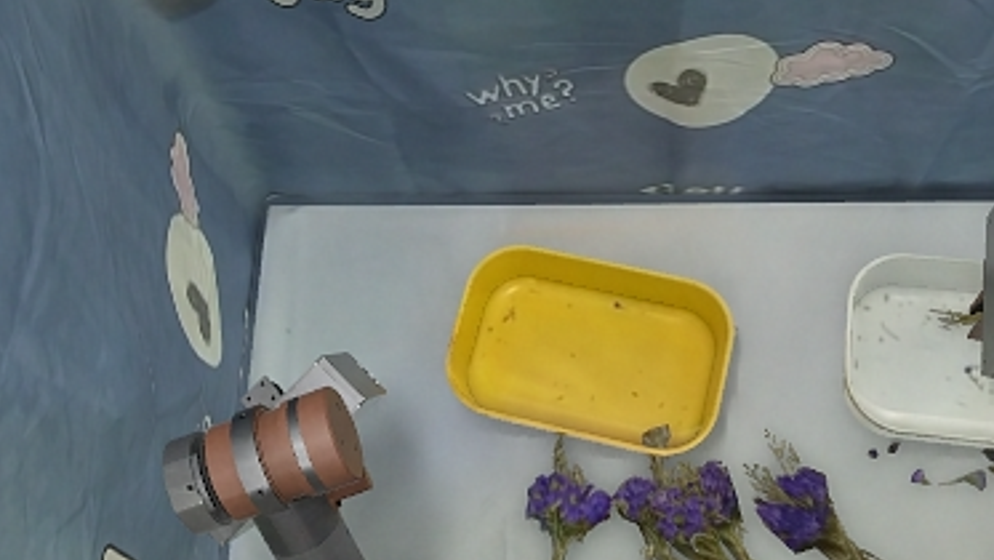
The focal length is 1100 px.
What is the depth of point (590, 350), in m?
1.024
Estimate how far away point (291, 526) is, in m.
0.612
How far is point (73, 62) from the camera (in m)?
0.703
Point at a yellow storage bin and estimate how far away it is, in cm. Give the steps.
Position in the image: (510, 364)
Edge pixels: (455, 319), (724, 378)
Size in the image = sqrt((724 - 455)^2 + (378 - 319)^2) = 275 px
Actual size ≈ 24.6 cm
Distance = focal length * actual size / size in the image = 1100 * 24.6 / 275 = 98.4 cm
